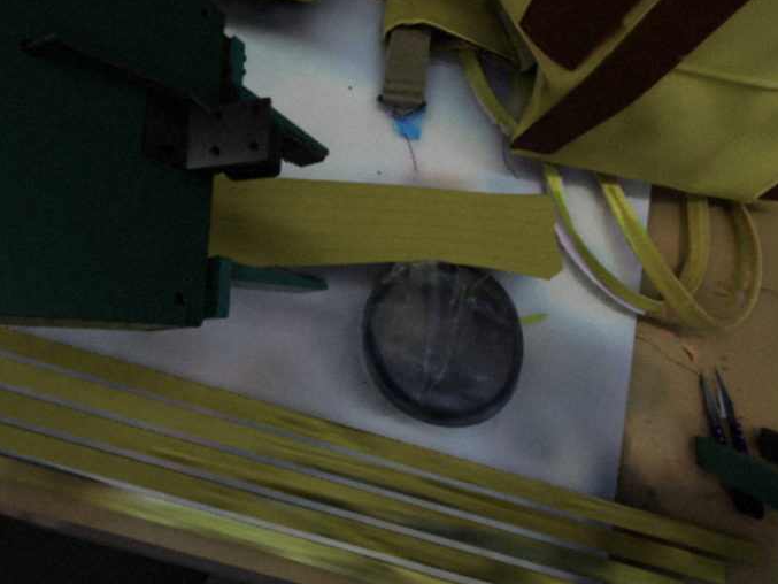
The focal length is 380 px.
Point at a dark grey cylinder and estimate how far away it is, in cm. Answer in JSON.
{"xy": [413, 338], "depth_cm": 23.0}
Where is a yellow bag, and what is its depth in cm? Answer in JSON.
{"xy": [688, 36], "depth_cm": 18.8}
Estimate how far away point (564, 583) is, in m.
0.27
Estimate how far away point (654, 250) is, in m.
0.30
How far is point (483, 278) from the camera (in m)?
0.24
